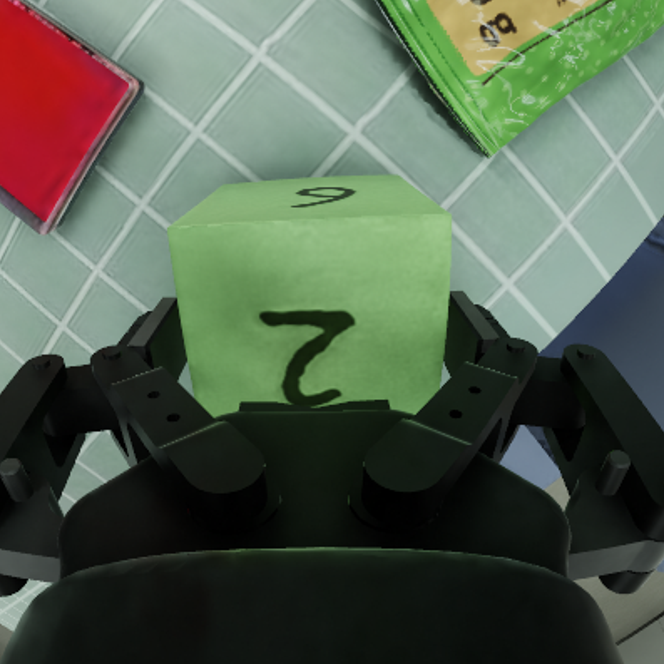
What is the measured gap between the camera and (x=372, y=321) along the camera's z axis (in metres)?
0.118

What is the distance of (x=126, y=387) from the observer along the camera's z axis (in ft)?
0.277

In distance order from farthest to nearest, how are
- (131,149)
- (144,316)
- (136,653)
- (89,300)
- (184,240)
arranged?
(89,300) → (131,149) → (144,316) → (184,240) → (136,653)

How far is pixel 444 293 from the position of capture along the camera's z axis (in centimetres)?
11.5

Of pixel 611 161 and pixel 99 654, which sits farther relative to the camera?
pixel 611 161

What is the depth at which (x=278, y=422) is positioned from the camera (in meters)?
0.087

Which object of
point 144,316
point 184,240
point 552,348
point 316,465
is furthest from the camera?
point 552,348

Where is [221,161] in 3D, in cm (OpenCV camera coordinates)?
(-4.2, -6.6, 16.4)

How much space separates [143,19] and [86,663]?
191 mm

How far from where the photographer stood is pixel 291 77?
0.150m

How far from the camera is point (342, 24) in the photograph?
14.1 cm

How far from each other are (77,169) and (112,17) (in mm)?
65

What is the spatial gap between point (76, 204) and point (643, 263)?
44.1 centimetres

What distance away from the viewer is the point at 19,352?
201mm

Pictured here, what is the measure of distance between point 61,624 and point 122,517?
0.037 meters

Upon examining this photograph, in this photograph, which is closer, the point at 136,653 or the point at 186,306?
the point at 136,653

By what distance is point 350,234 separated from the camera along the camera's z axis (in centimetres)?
10.7

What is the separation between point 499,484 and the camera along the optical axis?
71 mm

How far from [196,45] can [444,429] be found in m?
0.157

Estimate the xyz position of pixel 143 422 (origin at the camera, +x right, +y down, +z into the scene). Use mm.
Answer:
(-33, 17, 75)

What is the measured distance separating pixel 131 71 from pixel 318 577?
0.182 meters

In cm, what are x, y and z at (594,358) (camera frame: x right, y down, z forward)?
(6.6, 0.9, 10.2)

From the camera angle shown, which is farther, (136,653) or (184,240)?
(184,240)
